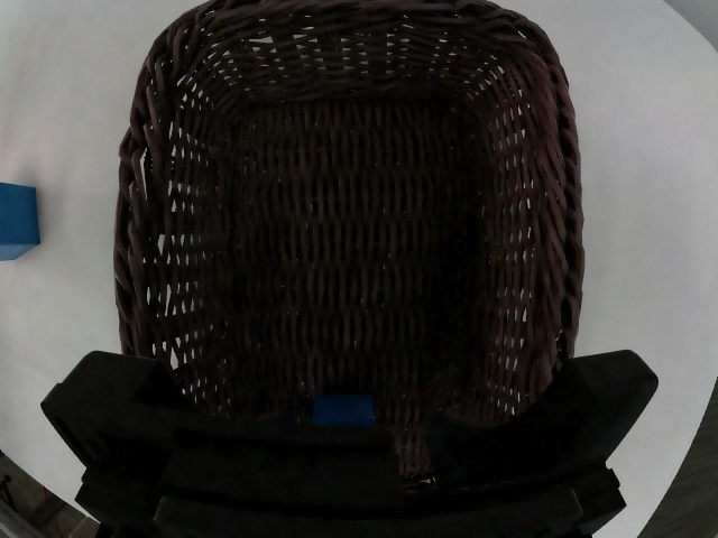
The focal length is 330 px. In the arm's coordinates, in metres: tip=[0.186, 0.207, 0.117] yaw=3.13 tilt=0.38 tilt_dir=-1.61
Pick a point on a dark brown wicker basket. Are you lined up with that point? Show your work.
Dark brown wicker basket: pixel (482, 33)
Spot straight below the gripper: (358, 398)
Offset right in the image ≈ 0.057 m
Offset up in the image ≈ 0.182 m
Image right, in the arm's axes = (cos(yaw), sin(yaw)) = (cos(3.13), sin(3.13)) = (-1.000, 0.012)
Image up, in the arm's axes = (-sin(yaw), cos(yaw)) = (-0.012, -1.000)
Move = offset right · image right + offset up · image up = 0.057 · (-1.000, 0.012) + 0.182 · (-0.012, -1.000) = (-0.059, -0.181) m
Goal = tip + move = (0.186, 0.207) + (-0.059, -0.181) = (0.127, 0.026) m
Distance to move = √((-0.059)² + (-0.181)²) = 0.190 m
Lined up (within 0.02 m)? 0.190 ≥ 0.02, so no
